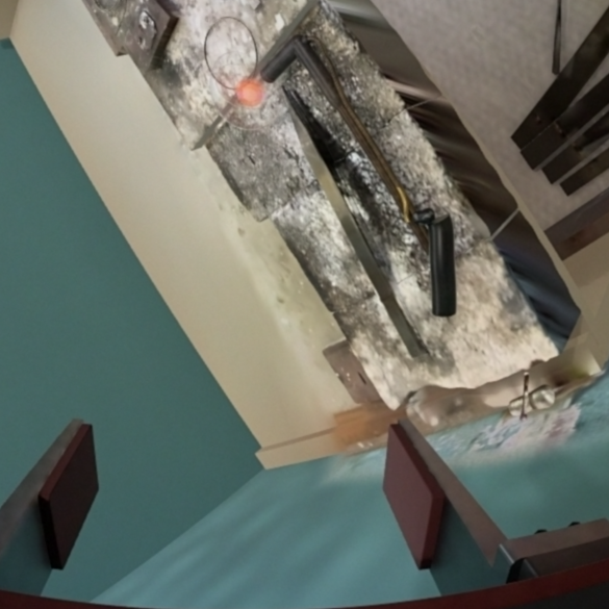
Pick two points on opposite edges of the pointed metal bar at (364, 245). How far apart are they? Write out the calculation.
Actual span ≈ 23.7 cm
Edge pixels: (281, 85), (421, 354)
Span in pixels = √((421 − 281)² + (354 − 85)²) = 303 px
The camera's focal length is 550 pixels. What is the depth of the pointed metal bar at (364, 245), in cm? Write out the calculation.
Depth = focal length × actual span ÷ span in pixels = 550 × 23.7 ÷ 303 = 43.0 cm
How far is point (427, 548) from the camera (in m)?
0.11
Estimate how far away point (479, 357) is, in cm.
37.6
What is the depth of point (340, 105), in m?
0.38
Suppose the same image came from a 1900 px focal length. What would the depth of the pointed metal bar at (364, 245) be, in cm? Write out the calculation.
Depth = focal length × actual span ÷ span in pixels = 1900 × 23.7 ÷ 303 = 148.6 cm
